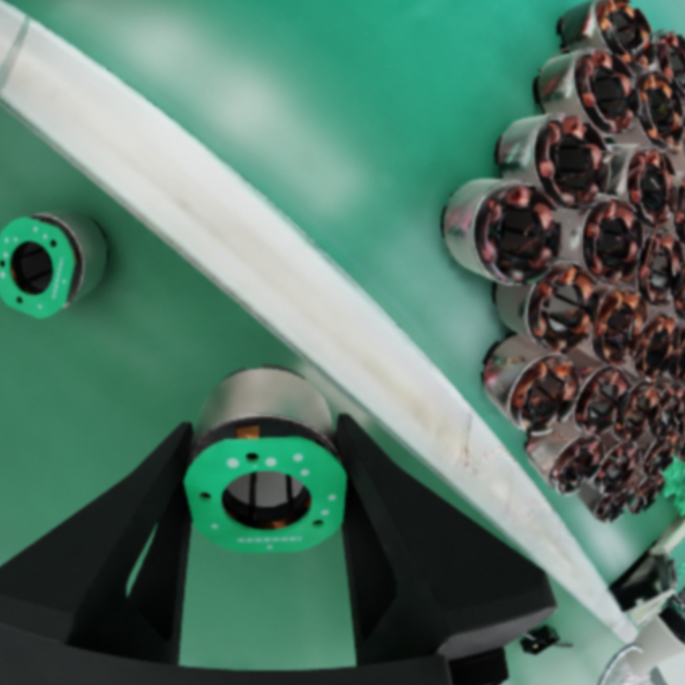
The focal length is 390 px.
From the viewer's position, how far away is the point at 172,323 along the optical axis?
185 millimetres

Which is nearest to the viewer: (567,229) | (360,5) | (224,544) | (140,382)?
(224,544)

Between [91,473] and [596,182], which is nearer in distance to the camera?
[596,182]

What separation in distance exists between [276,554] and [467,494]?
5.69 inches

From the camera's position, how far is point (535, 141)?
0.14 meters

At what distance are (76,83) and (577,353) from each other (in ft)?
0.96

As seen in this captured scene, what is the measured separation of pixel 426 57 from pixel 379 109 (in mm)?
38

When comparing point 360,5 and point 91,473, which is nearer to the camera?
point 360,5

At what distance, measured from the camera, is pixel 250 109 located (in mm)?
144

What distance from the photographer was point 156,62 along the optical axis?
12.7 centimetres

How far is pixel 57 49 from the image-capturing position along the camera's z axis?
0.11 metres

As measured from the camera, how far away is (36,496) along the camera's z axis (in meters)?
0.21

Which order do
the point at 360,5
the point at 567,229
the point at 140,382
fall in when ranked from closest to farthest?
the point at 360,5 < the point at 567,229 < the point at 140,382

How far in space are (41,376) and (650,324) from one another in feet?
1.16

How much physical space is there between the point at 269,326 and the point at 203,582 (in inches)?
9.09

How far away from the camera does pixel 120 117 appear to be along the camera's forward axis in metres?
0.13

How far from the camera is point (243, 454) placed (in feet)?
0.28

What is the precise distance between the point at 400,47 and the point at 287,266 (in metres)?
0.12

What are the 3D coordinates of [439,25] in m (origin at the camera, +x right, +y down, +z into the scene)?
(0.053, -0.149, 0.142)

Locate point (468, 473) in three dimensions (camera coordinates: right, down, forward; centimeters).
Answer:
(8.4, 8.4, 23.9)

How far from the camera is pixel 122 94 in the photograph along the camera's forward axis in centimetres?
12.8

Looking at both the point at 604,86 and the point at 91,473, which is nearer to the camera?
the point at 604,86

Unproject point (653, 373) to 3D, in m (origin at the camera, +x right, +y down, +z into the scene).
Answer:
(0.196, 0.016, 0.194)
